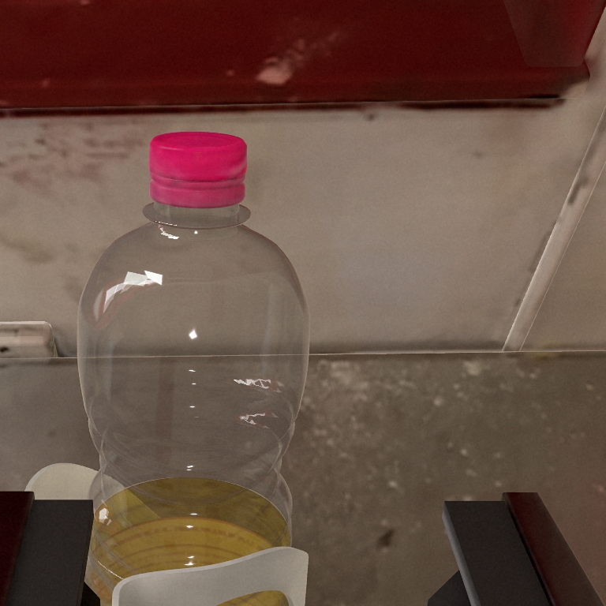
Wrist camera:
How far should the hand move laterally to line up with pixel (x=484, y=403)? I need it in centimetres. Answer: In the left-right direction, pixel (x=484, y=403) is displaced from the claw by 14.3 centimetres right.
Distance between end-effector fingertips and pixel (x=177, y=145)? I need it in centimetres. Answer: The gap from the gripper tips to pixel (x=177, y=145) is around 15.1 centimetres.
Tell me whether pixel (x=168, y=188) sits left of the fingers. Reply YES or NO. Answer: YES.
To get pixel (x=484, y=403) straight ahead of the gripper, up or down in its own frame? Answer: In the gripper's frame, pointing straight at pixel (x=484, y=403) requires the gripper to move down.
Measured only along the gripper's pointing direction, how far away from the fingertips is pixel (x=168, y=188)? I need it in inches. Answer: Ignoring sideways offset, pixel (x=168, y=188) is ahead of the fingertips along the approach axis by 5.9 inches.
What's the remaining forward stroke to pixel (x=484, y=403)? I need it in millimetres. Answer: Along the gripper's pointing direction, pixel (x=484, y=403) lies ahead of the fingertips by 311 millimetres.
